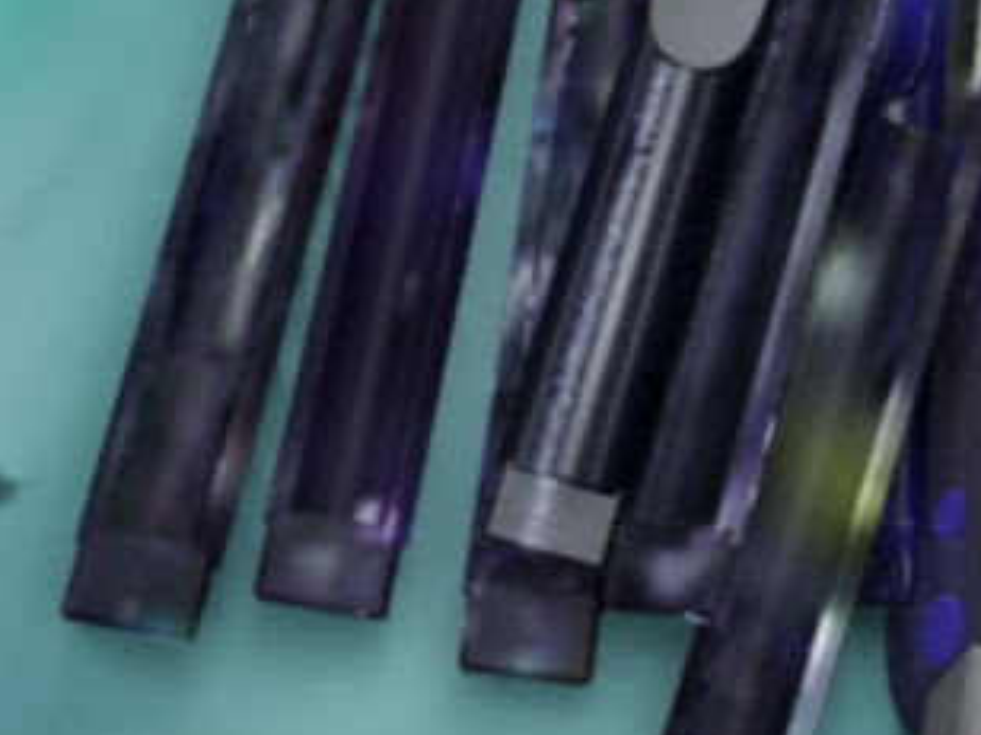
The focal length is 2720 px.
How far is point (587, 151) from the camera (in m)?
0.448
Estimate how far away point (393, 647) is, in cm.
41.6
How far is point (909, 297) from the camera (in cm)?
42.7
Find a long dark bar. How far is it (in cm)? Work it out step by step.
Location: (415, 259)
Opposite edges: (331, 223), (467, 251)
Size in pixels = √((467 − 331)² + (251 − 223)²) = 139 px
Actual size ≈ 2.2 cm
Depth = focal length × actual size / size in pixels = 2720 × 2.2 / 139 = 43.1 cm
